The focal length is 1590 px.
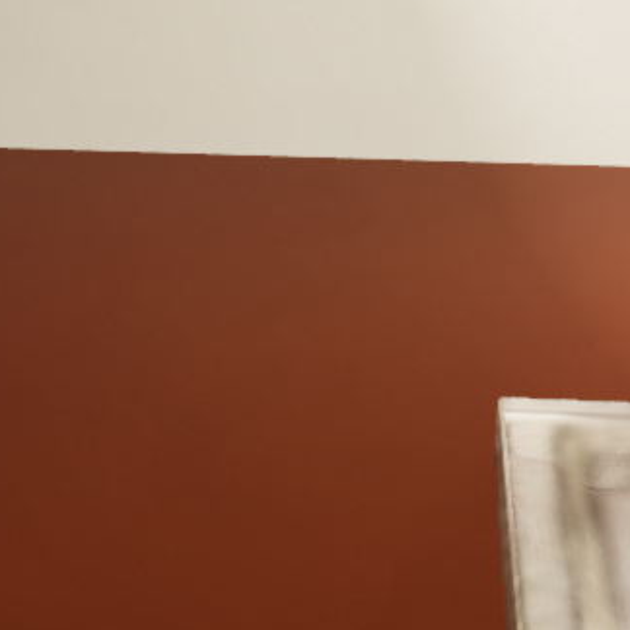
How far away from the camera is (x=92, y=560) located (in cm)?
220.6

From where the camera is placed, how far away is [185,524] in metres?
2.31

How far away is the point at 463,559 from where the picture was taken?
223.2 centimetres

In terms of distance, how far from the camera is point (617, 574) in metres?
0.56

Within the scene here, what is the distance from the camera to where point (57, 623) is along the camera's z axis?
2050 millimetres

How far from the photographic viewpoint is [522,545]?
0.56m

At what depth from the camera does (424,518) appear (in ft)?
7.70
